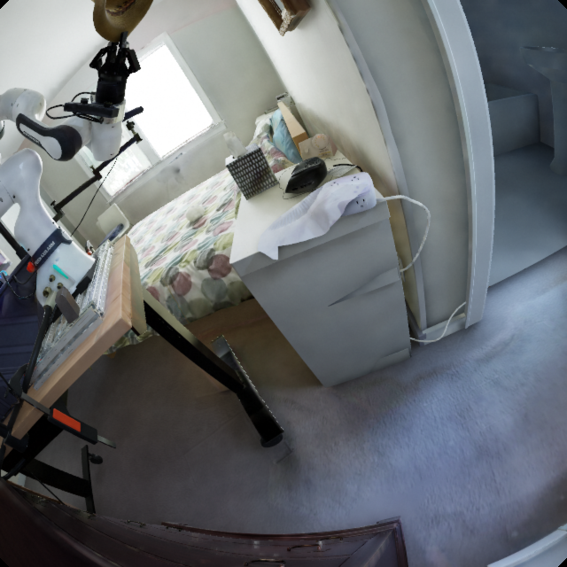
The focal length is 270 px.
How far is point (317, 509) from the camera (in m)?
0.677
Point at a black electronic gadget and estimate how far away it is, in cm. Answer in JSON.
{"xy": [304, 174], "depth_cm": 63.8}
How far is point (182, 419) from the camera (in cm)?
118.3
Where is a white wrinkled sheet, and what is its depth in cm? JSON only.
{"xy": [296, 218], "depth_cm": 57.2}
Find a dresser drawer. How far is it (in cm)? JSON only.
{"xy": [307, 553], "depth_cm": 32.6}
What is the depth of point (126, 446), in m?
1.189
